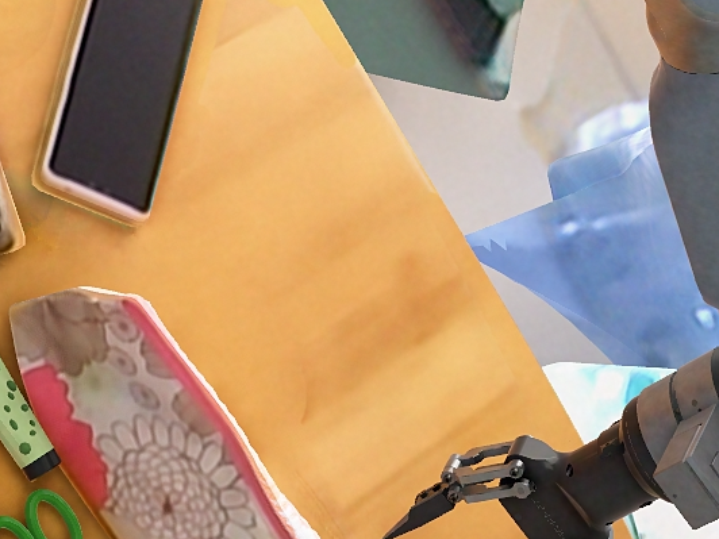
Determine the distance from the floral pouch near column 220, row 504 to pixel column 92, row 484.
Roughly 9 centimeters
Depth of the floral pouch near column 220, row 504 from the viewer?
Roughly 205 centimeters
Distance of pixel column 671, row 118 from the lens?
Roughly 189 centimeters
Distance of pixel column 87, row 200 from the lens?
Roughly 213 centimeters
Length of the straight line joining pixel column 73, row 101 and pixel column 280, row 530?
Roughly 30 centimeters
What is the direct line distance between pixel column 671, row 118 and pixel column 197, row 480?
Roughly 37 centimeters
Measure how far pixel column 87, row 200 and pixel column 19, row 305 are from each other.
Roughly 9 centimeters
